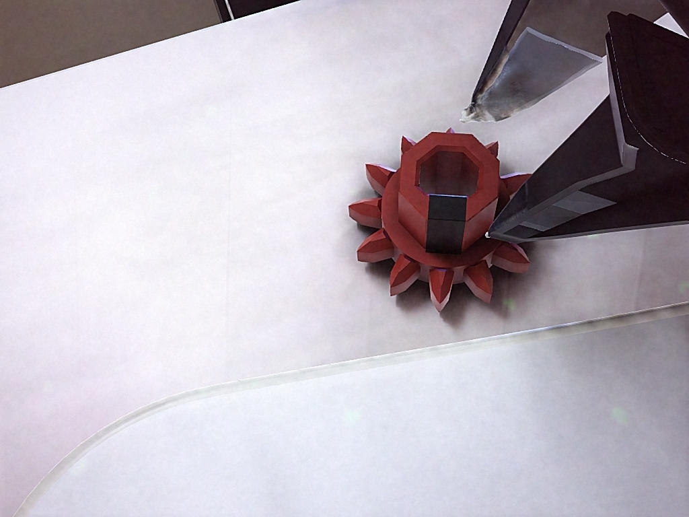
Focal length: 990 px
**What's the camera's distance to the red gear at [465, 199]? (in centimetres) Tell me briefly.**
Estimated at 23.7 cm.

**The spot at pixel [192, 38] is how far from the camera? (in centimetres) Tell me briefly.**
Close to 29.6 cm.

**Please tell me the depth of the spot at pixel [5, 325] as seen from the camera. (in centimetres) Tell me briefly.**
Looks like 26.3 cm.

**What's the depth of the spot at pixel [150, 115] in this frame? (in centimetres) Tell me briefly.**
The spot at pixel [150, 115] sits about 28.6 cm away.

**Could you estimate how far the spot at pixel [105, 223] is from the camera? (in centimetres) Tell me briefly.**
27.3 cm.

**Camera distance of the spot at pixel [177, 135]? (in centimetres) Tell me briefly.**
Roughly 28.3 cm from the viewpoint.

